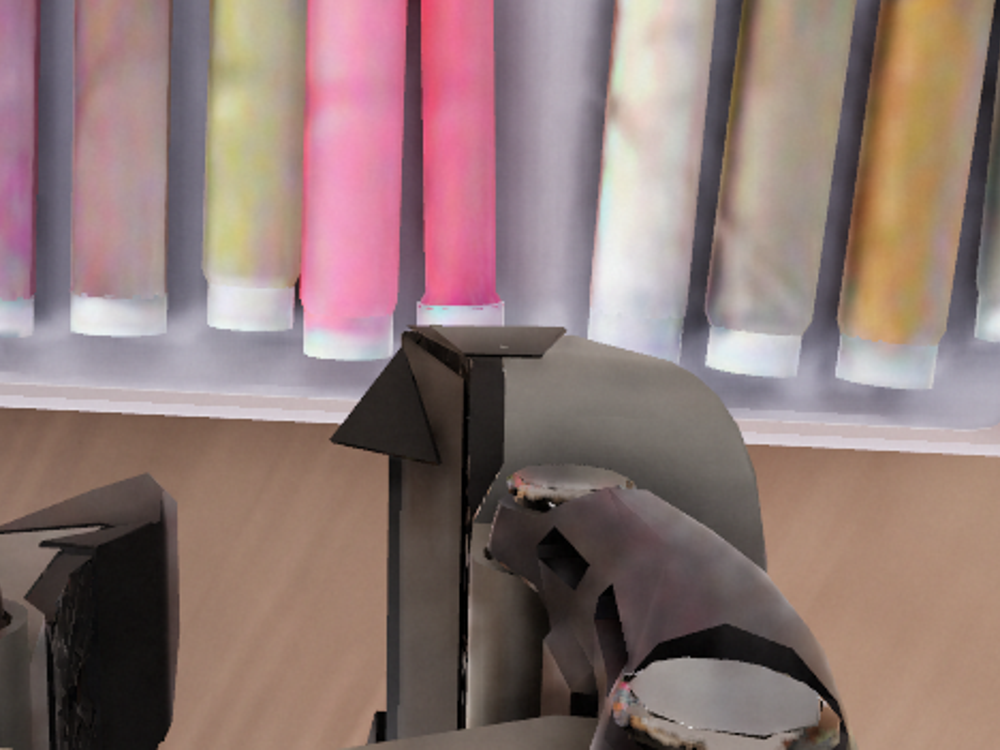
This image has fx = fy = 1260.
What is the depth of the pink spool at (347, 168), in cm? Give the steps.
Real size ≈ 1.3 cm
Edges: (303, 167), (401, 171)
Size in pixels = √((401 − 303)² + (171 − 167)²) = 98 px
Distance = focal length × real size ÷ size in pixels = 1260 × 1.3 ÷ 98 = 16.7 cm
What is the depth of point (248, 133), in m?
0.17
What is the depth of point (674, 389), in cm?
8.9
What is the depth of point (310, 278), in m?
0.17
